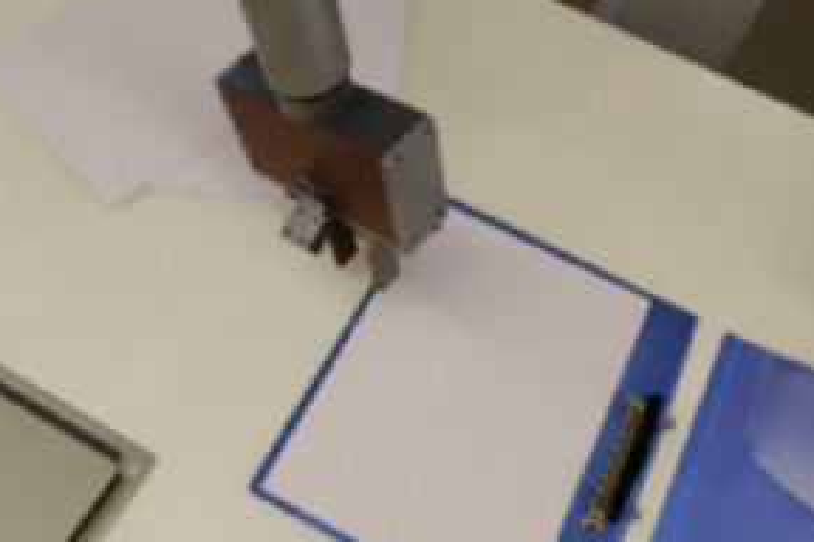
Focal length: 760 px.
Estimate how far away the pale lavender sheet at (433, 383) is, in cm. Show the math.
Actual size ≈ 20.8 cm
Edge pixels: (349, 338), (584, 464)
Size in pixels = √((584 − 349)² + (464 − 338)²) = 267 px
Depth = focal length × actual size ÷ size in pixels = 760 × 20.8 ÷ 267 = 59.2 cm
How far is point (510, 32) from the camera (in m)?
0.777
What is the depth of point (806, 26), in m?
1.900
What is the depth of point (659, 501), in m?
0.585
